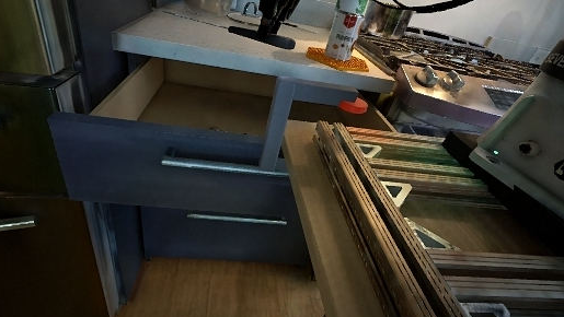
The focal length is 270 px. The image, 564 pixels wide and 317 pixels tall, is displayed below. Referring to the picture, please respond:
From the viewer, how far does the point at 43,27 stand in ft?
1.21

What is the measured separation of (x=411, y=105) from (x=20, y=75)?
0.79 m

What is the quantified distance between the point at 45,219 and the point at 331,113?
0.81 m

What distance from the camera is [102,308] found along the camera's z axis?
79.9 centimetres

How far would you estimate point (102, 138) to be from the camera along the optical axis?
0.39 m

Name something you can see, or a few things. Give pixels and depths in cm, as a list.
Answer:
- steel bowl (202,2): 84.4 cm
- dark handled utensil (280,42): 46.6 cm
- orange hexagonal trivet (322,58): 71.0 cm

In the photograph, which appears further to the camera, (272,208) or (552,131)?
(272,208)

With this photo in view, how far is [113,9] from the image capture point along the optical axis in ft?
1.81

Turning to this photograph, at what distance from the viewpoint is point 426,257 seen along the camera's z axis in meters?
0.22

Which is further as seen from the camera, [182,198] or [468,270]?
[182,198]

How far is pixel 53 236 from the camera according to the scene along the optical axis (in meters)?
0.59

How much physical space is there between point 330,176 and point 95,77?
509mm

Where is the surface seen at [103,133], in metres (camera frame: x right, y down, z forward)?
(-0.261, -0.036, 0.383)

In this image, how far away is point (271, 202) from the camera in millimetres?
505

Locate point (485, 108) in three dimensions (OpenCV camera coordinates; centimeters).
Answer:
(49.3, -12.3, 68.8)

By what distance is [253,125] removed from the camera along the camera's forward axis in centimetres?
74.8

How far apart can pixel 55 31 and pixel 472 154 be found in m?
0.61

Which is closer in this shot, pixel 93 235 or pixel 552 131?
pixel 552 131
